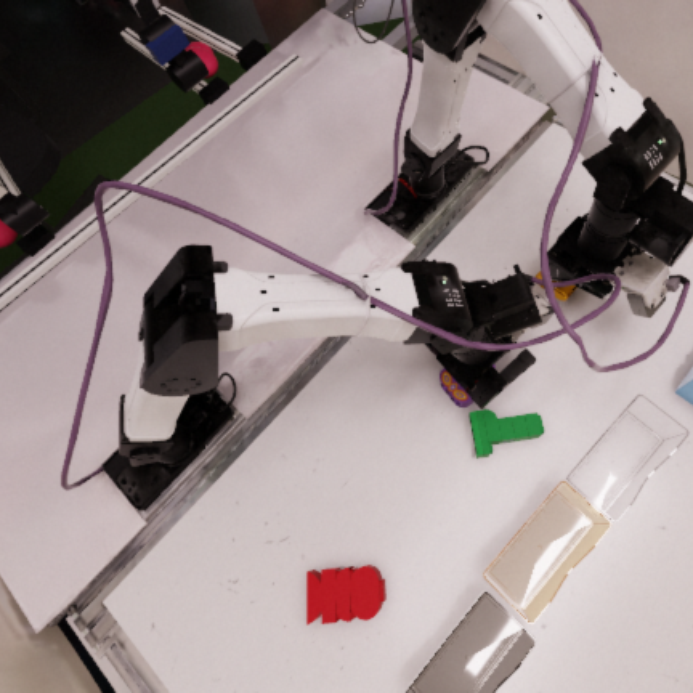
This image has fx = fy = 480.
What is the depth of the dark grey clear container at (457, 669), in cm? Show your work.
Actual span ≈ 8.8 cm
Edges: (444, 640), (500, 684)
Span in the image = √((500 - 444)² + (684 - 640)²) = 71 px
Depth = focal length · actual span / span in the image = 480 · 8.8 / 71 = 59.5 cm
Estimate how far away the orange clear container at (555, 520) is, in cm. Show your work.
Actual span ≈ 16.3 cm
Edges: (505, 601), (589, 502)
Span in the image = √((589 - 505)² + (601 - 502)²) = 130 px
Depth = focal length · actual span / span in the image = 480 · 16.3 / 130 = 60.2 cm
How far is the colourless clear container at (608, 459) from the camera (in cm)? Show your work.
Actual span ≈ 16.3 cm
Edges: (589, 502), (666, 412)
Span in the image = √((666 - 589)² + (502 - 412)²) = 118 px
Depth = focal length · actual span / span in the image = 480 · 16.3 / 118 = 66.3 cm
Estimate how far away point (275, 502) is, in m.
0.71
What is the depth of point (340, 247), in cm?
85.5
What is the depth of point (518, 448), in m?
0.71
